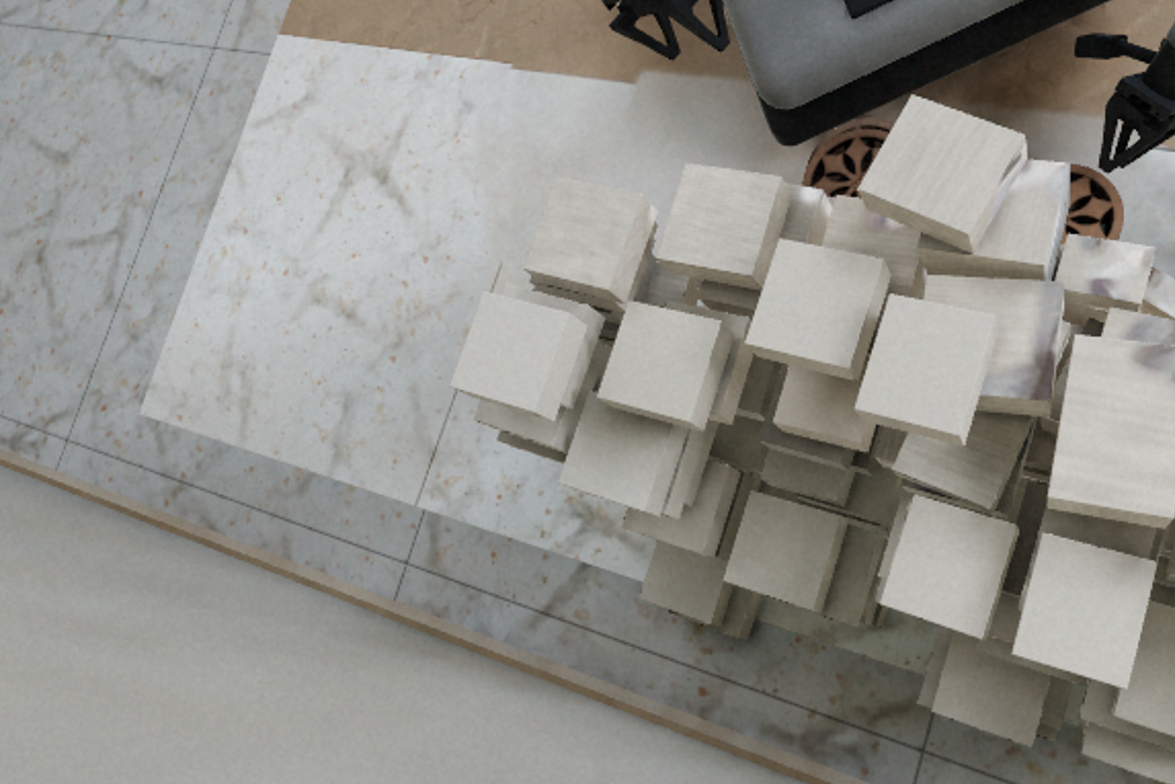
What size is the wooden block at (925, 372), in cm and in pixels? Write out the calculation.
Real size: about 10.3 cm
Edges: (908, 430), (945, 305)
Apparent size = sqrt((945 - 908)^2 + (430 - 305)^2) = 130 px
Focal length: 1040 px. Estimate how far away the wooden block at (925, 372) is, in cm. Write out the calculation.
Depth = focal length * real size / apparent size = 1040 * 10.3 / 130 = 82.4 cm
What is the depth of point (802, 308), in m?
0.90
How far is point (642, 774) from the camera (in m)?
0.96
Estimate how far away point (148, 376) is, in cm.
182.6
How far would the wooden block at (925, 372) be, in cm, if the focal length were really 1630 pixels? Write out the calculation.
Depth = focal length * real size / apparent size = 1630 * 10.3 / 130 = 129.1 cm
